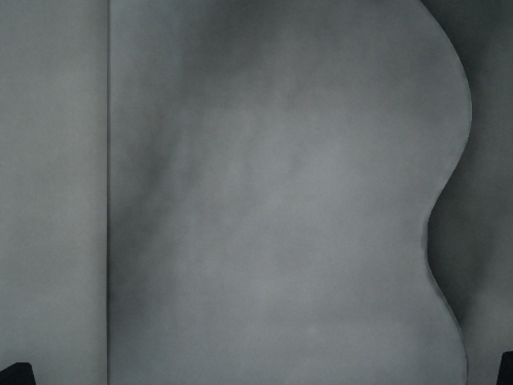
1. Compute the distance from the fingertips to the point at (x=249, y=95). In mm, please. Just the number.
62
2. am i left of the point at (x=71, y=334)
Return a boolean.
False
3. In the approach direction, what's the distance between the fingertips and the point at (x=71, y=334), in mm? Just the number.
23
